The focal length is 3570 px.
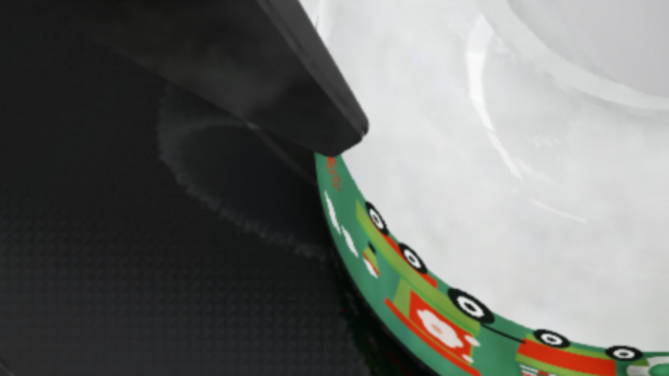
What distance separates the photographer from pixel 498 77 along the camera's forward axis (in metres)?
0.585

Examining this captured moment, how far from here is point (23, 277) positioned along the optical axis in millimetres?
665

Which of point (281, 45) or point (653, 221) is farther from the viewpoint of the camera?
point (653, 221)

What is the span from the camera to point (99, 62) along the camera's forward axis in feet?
2.235

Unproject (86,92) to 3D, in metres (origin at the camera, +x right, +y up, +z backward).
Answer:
(-0.047, 0.018, -0.679)

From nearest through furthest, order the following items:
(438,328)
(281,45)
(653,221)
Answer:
1. (281,45)
2. (653,221)
3. (438,328)

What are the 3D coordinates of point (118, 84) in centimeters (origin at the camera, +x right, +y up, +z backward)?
(-4.1, 2.0, -67.9)

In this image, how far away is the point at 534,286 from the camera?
0.597 m

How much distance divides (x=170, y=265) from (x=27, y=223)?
0.093 feet

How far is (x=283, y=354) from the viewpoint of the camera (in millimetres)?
658

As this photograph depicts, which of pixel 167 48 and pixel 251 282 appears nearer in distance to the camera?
pixel 167 48

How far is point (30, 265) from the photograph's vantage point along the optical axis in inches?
26.20

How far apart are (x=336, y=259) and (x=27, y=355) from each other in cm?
6.0

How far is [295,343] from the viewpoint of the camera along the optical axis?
0.659 m

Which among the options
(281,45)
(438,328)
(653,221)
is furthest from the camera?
(438,328)

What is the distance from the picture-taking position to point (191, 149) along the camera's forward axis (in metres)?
0.674

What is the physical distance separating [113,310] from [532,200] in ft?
0.355

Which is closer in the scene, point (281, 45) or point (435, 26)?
point (281, 45)

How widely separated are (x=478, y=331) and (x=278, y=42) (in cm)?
16.8

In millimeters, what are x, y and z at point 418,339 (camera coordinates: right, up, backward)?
(15, -27, -647)

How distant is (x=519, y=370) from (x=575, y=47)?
73mm

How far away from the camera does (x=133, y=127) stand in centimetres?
67.6
